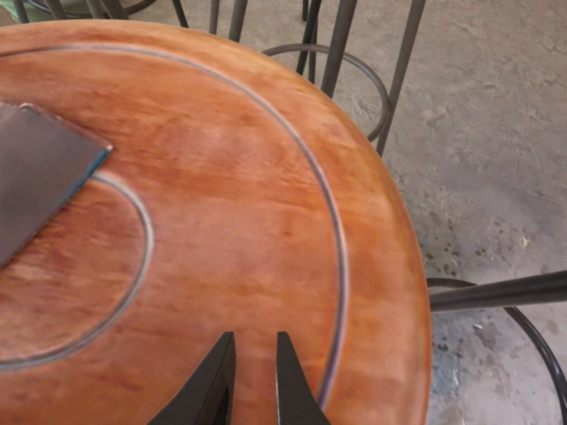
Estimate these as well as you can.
The camera's distance to pixel column 515, row 193 comes out to 45.7 in.
The estimated distance from pixel column 67, row 352 to pixel column 338, row 275 is 4.2 in.
A string stretched from pixel column 557, row 313 to pixel column 515, row 193 would measure 16.0 in.
